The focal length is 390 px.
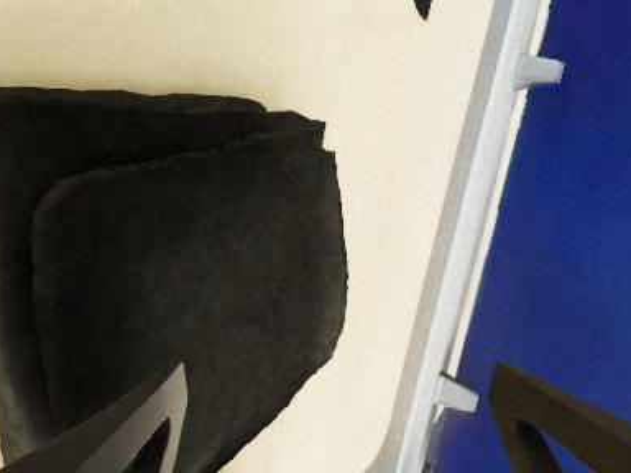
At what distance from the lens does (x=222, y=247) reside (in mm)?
147

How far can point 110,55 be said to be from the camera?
145 mm

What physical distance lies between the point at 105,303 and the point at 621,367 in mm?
745

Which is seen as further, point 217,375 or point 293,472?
point 293,472

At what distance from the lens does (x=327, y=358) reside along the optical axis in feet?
0.84

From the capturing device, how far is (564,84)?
694mm

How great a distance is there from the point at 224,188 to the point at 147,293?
4.5 centimetres

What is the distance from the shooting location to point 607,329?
62.4 centimetres

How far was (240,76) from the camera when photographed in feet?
0.68

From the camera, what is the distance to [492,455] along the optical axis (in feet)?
2.21

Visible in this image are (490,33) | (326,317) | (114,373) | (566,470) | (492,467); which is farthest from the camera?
(490,33)

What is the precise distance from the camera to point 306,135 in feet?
0.67

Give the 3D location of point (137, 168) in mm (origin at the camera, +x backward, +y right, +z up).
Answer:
(-106, -50, 19)

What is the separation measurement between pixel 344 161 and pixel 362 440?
457mm

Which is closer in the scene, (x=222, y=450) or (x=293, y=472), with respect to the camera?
(x=222, y=450)

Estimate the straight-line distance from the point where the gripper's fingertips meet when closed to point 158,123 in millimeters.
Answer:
95

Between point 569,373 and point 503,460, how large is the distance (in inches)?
7.16

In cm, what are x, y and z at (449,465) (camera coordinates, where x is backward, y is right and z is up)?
(-70.3, 23.6, -40.6)

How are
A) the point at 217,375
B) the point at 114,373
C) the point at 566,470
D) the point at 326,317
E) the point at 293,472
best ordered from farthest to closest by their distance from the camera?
the point at 566,470 → the point at 293,472 → the point at 326,317 → the point at 217,375 → the point at 114,373

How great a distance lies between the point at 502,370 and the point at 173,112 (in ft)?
0.41

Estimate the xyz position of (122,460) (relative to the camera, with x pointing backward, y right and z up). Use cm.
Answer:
(-7.5, -3.8, -4.4)

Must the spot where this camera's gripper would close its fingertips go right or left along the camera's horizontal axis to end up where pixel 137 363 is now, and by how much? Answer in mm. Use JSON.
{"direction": "left", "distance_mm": 63}

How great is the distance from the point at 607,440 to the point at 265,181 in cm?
13.3

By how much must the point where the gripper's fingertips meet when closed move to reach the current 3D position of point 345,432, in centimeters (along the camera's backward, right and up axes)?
(-39.8, 3.2, -21.5)

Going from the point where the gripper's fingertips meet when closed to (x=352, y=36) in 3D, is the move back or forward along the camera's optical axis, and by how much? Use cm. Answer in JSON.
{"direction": "forward", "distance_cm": 18.8}

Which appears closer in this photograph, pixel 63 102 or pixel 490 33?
pixel 63 102

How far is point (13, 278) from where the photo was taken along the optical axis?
0.09 m
